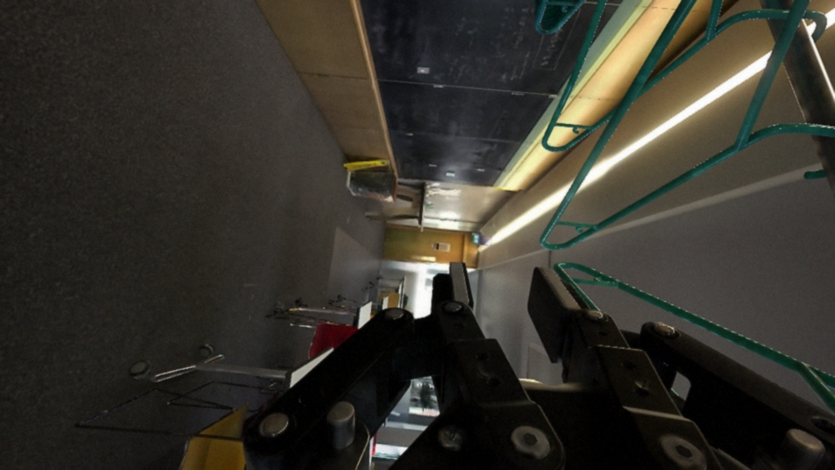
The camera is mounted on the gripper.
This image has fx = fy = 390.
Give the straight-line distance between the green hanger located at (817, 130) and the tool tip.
350 mm
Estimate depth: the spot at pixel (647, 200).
418 mm
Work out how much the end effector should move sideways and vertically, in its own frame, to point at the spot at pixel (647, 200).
right by 208 mm, then down by 29 mm
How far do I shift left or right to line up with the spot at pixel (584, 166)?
right by 126 mm
